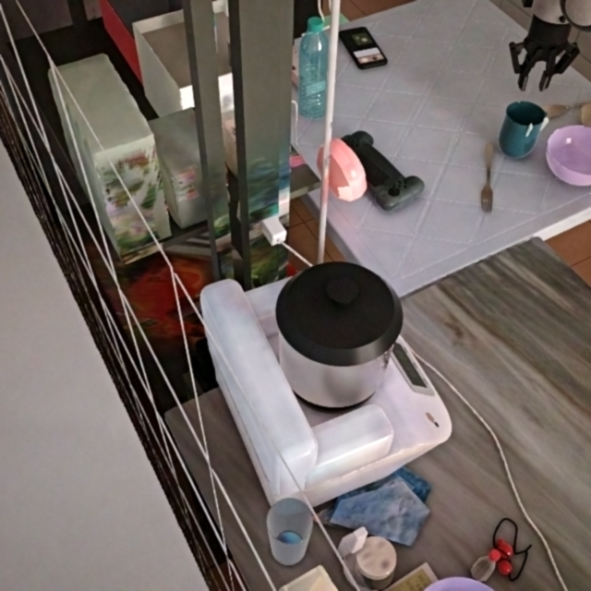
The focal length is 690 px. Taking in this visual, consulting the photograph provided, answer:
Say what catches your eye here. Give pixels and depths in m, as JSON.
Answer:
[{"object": "blue wrapper", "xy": [404, 519], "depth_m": 1.034}, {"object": "tumbler", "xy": [296, 524], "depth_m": 0.991}, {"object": "jar", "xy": [370, 562], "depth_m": 0.934}, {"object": "dark teal mug", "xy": [515, 135], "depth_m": 1.458}, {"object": "phone", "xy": [355, 42], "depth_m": 1.745}]

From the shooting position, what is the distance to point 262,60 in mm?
972

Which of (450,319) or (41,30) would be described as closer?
(450,319)

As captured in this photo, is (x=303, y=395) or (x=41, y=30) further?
(x=41, y=30)

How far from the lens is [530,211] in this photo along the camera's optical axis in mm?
1426

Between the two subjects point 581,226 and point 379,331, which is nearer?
point 379,331

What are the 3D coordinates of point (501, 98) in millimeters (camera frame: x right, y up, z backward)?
(489, 467, -1636)

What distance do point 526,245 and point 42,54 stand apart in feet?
3.75

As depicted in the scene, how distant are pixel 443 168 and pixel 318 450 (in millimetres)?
824

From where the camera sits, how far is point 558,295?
1.30 metres

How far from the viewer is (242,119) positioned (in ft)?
3.42

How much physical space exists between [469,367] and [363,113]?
69.4 centimetres

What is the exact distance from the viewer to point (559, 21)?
1.25 m

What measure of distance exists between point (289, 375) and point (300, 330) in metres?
0.11

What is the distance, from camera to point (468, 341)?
1235 millimetres

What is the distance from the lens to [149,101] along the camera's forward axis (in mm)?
1472

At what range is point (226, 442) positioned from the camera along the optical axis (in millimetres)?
1108

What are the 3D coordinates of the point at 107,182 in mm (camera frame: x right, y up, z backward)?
(-293, 176, -1077)
